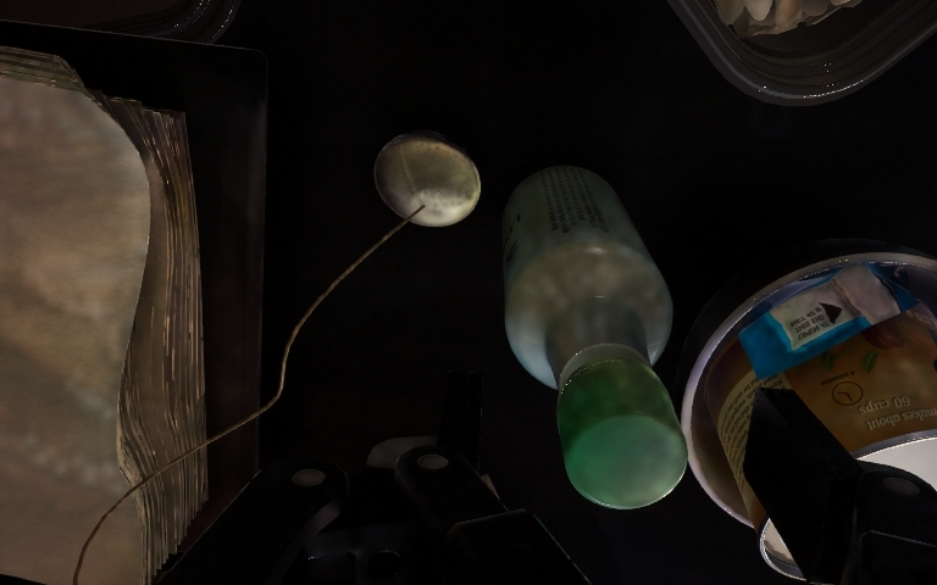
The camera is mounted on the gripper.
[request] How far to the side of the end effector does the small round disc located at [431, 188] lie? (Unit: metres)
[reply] left: 0.048
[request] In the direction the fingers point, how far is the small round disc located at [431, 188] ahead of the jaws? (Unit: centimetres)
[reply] 12.2
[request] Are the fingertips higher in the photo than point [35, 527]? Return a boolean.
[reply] True
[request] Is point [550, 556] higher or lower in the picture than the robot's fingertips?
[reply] Lower
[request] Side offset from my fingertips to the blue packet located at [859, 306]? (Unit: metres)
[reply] right: 0.081
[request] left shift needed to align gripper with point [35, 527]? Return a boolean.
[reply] True
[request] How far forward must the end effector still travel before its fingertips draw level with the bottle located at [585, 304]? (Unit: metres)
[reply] 0.034
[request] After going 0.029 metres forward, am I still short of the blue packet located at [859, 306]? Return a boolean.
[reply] True
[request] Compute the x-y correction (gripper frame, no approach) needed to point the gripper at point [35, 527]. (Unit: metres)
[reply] left: 0.185 / down: 0.084
